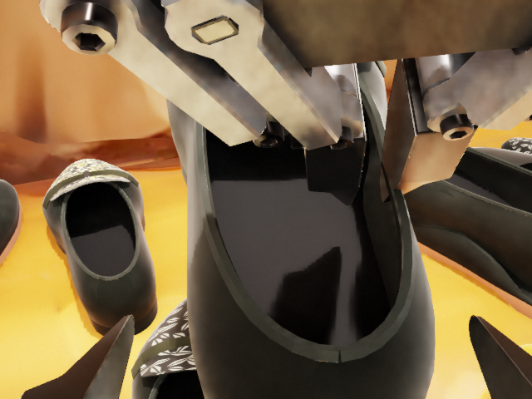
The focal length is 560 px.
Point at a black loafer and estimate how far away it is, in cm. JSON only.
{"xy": [104, 251], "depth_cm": 48.2}
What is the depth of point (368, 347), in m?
0.10
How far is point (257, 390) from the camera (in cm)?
10.3
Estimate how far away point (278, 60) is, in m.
0.07
